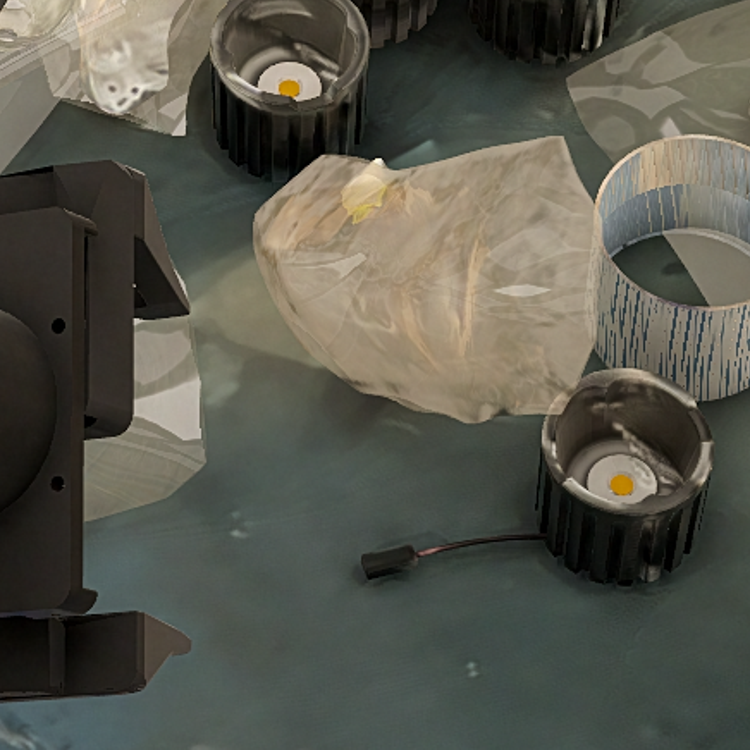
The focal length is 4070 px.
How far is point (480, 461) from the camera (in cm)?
152.0
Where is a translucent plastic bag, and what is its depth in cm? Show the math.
Location: (516, 255)
Edge pixels: (422, 165), (443, 414)
Span in pixels = sqrt((443 - 422)^2 + (414 - 165)^2) = 250 px
Real span: about 9.2 cm
Distance from the camera = focal length * real span / span in pixels = 4070 * 9.2 / 250 = 149.8 cm
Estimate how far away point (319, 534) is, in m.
1.508
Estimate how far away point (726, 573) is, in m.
1.486
